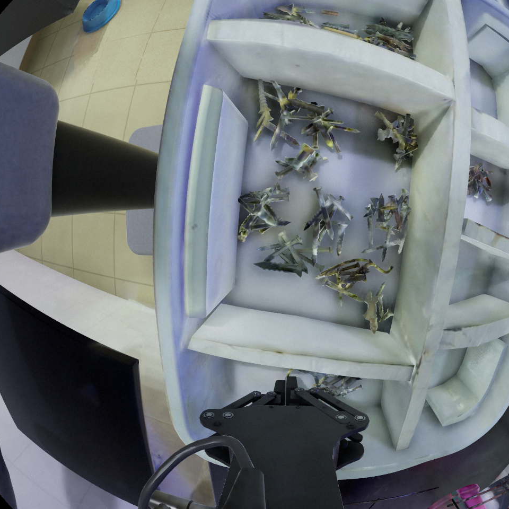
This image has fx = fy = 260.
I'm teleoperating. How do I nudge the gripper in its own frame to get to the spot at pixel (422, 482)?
right: 0.205 metres, down: 0.243 metres and forward: 0.074 metres

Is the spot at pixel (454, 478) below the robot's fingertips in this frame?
yes

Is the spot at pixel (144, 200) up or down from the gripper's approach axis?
up

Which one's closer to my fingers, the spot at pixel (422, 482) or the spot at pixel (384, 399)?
the spot at pixel (384, 399)

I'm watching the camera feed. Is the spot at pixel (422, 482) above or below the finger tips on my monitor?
below

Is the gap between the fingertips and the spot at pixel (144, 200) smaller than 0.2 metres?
no

